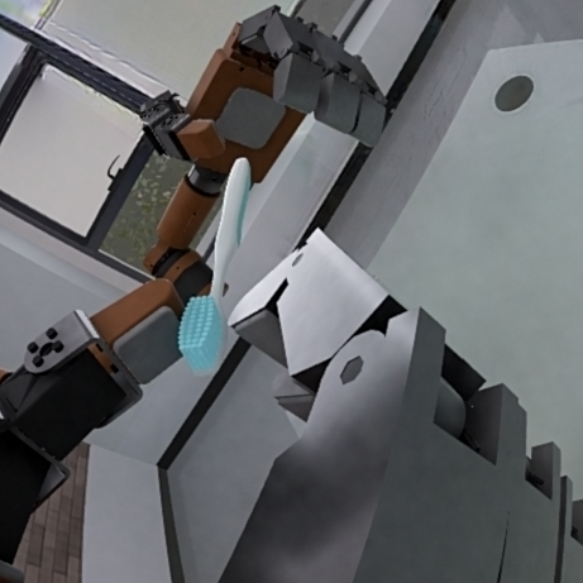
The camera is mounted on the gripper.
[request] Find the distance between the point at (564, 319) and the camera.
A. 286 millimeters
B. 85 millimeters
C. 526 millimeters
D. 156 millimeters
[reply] A
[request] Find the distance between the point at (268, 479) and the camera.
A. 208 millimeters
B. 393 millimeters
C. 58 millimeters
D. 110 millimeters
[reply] C
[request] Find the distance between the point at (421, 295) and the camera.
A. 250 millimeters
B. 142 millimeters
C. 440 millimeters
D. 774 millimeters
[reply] C
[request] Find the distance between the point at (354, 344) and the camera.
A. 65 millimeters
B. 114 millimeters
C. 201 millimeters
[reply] A
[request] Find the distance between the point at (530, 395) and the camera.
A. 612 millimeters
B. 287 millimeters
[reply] B
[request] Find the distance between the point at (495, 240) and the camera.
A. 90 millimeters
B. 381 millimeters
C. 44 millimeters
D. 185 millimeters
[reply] B
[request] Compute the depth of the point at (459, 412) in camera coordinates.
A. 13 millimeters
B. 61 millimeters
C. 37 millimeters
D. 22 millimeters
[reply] B
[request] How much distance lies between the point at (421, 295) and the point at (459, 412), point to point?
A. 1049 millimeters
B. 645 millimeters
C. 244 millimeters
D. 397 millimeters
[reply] D
